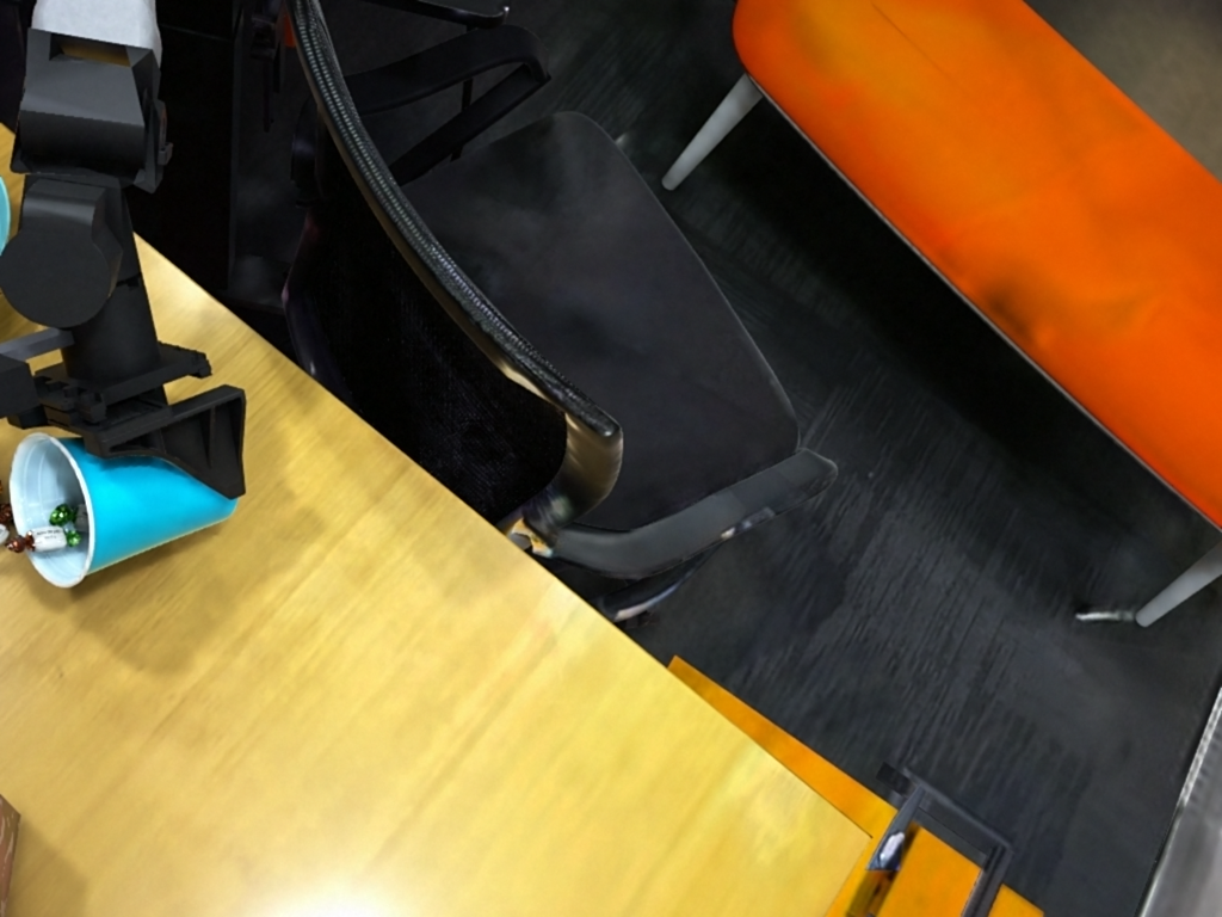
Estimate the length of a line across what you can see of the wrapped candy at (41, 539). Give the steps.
True size ≈ 4.1 cm
Opposite edges: (9, 539), (79, 539)
Size in pixels = 79 − 9 = 70 px
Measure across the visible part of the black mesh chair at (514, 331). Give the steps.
True size ≈ 56.8 cm
Opposite edges: (292, 31), (694, 573)
Size in pixels = √((694 − 292)² + (573 − 31)²) = 675 px
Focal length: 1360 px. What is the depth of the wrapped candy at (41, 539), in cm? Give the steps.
Distance from the camera = focal length × true size ÷ size in pixels = 1360 × 4.1 ÷ 70 = 79.7 cm
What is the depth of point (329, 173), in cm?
123.2
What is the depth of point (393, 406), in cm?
130.3
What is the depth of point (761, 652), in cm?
186.1
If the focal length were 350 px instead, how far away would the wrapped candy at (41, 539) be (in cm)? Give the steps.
Distance from the camera = focal length × true size ÷ size in pixels = 350 × 4.1 ÷ 70 = 20.5 cm
